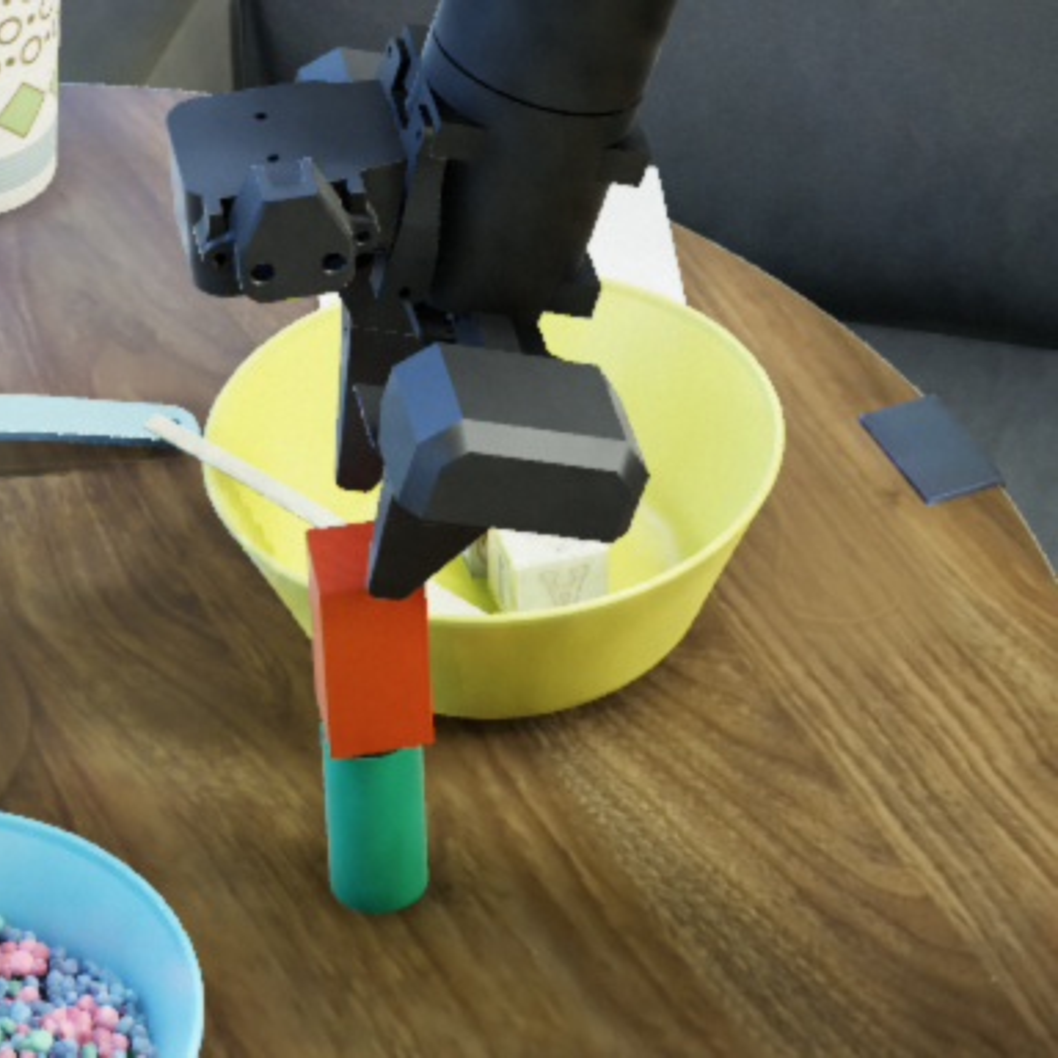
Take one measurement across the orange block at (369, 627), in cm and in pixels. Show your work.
Real size: about 6.6 cm
Edge pixels: (362, 521), (379, 752)
Apparent size = sqrt((379 - 362)^2 + (752 - 521)^2) = 232 px
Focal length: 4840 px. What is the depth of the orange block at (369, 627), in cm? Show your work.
Depth = focal length * real size / apparent size = 4840 * 6.6 / 232 = 137.7 cm
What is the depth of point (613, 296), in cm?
150.1
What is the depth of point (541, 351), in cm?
124.7
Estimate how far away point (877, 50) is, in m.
2.58
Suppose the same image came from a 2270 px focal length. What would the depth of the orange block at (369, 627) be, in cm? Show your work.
Depth = focal length * real size / apparent size = 2270 * 6.6 / 232 = 64.6 cm
